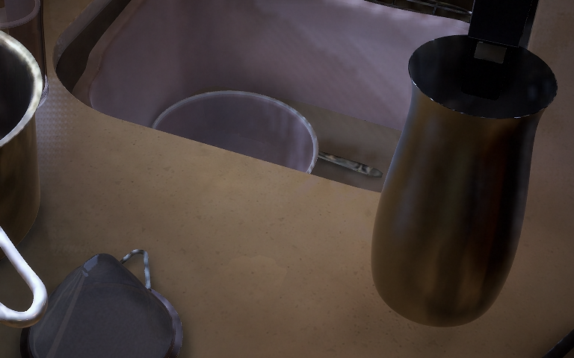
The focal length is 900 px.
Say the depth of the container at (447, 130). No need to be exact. about 0.46 m
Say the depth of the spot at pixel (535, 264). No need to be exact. about 0.65 m
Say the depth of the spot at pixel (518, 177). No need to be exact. about 0.48 m
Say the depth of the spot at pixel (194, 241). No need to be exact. about 0.64 m
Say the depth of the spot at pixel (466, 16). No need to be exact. about 1.35 m
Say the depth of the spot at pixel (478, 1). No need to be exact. about 0.43 m
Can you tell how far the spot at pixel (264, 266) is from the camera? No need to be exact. about 0.63 m
